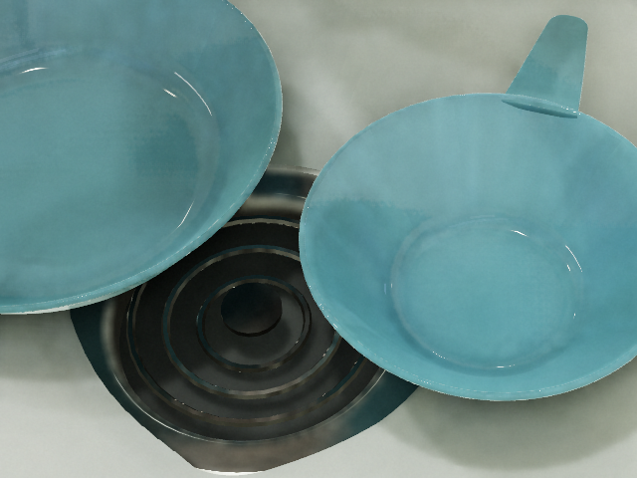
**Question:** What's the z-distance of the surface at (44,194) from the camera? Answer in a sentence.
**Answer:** In this image, the depth of the surface at (44,194) is roughly 0.393 m.

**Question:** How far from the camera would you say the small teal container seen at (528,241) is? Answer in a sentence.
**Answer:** Measured from the camera, the small teal container seen at (528,241) is 0.372 m away.

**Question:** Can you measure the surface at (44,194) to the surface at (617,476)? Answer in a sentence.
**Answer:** The vector from the surface at (44,194) to the surface at (617,476) has a length of 0.191 m.

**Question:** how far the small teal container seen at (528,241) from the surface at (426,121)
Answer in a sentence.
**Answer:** The small teal container seen at (528,241) and the surface at (426,121) are 0.046 m apart.

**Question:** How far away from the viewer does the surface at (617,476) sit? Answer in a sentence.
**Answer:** The surface at (617,476) lies at roughly 0.325 m from the camera.

